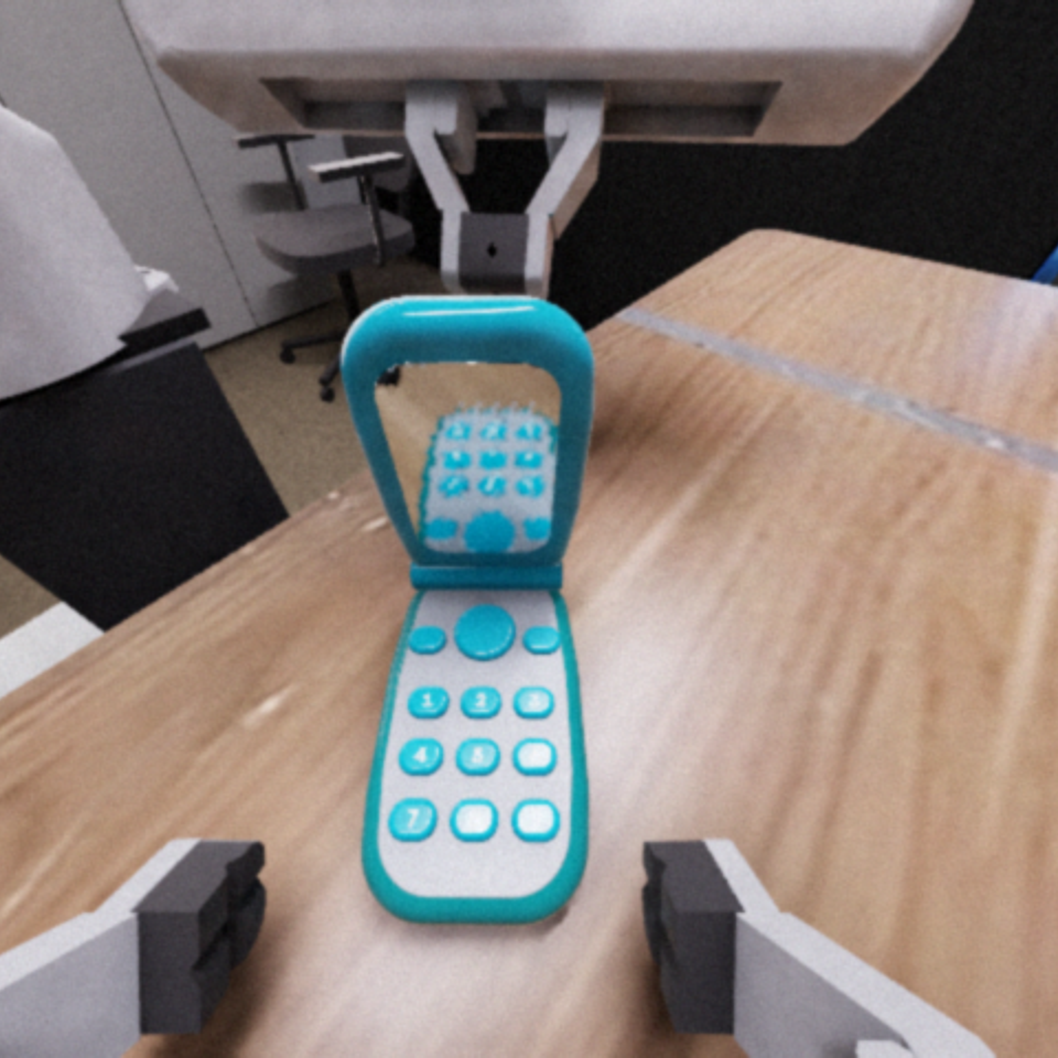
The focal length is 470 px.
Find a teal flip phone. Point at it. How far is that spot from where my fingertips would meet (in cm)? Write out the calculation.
Where the fingertips would meet: at (455, 870), depth ≈ 8.5 cm
Teal flip phone: at (488, 765), depth ≈ 10.5 cm
Ahead = object depth - fingertip depth = 10.5 - 8.5 = 2.0 cm
Right of the fingertips ≈ 0.5 cm
Down from the fingertips ≈ -0.9 cm
Straight-line distance = √(ahead² + right² + down²) = √(2.0² + 0.5² + (-0.9)²) = 2.2 cm
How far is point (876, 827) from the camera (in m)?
0.110
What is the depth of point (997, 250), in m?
1.052
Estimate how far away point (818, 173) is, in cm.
120.3
